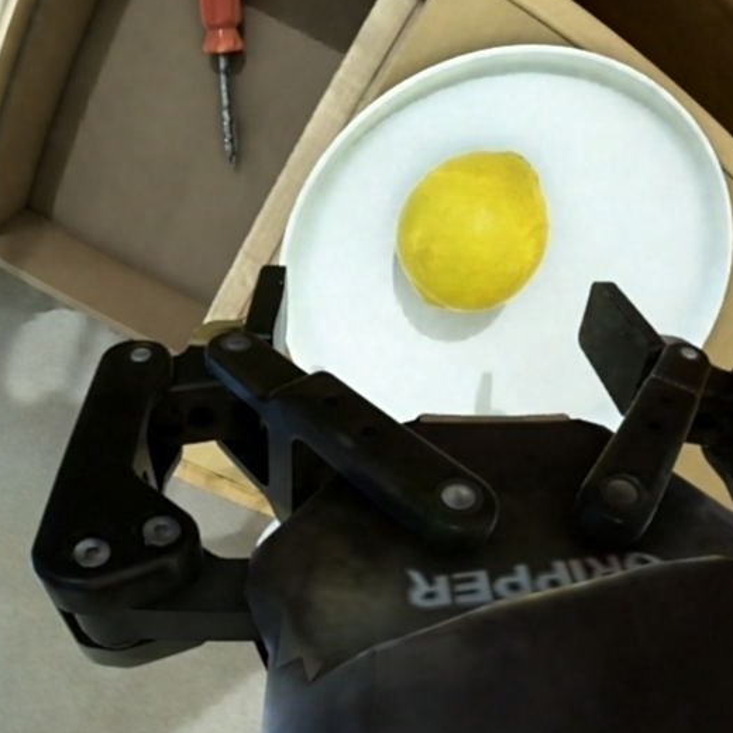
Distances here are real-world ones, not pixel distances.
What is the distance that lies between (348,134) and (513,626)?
24.1cm

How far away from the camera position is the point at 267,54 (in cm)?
39.0

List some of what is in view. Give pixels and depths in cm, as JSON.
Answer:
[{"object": "yellow lemon", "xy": [492, 233], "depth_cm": 22.2}]

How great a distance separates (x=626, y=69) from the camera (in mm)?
228

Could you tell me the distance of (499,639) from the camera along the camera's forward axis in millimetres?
42

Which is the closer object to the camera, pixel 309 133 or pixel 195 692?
pixel 309 133

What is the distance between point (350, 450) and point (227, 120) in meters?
0.389

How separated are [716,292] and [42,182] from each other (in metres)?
0.541

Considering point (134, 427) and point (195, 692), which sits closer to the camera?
point (134, 427)

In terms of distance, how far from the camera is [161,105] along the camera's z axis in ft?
1.343

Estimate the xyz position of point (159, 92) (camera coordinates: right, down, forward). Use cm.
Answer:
(-16.7, -21.8, 40.3)

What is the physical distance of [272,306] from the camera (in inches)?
5.11

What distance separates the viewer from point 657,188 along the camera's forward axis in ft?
0.909

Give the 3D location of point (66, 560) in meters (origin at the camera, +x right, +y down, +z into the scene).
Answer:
(-0.038, 0.027, 0.065)

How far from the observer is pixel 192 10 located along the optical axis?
36.6cm

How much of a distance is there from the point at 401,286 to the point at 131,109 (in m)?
0.287

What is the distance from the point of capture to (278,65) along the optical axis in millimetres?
395

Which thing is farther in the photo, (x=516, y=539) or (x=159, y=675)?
(x=159, y=675)
